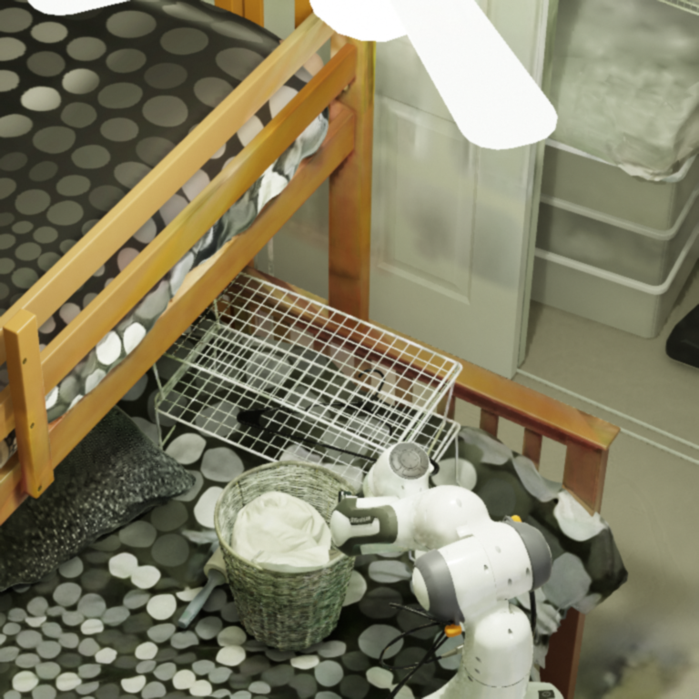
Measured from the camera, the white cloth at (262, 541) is 4.2 metres away.
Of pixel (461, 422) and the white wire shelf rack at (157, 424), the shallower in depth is the white wire shelf rack at (157, 424).
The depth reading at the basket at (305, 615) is 4.2 metres.
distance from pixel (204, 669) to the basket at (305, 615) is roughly 0.2 metres
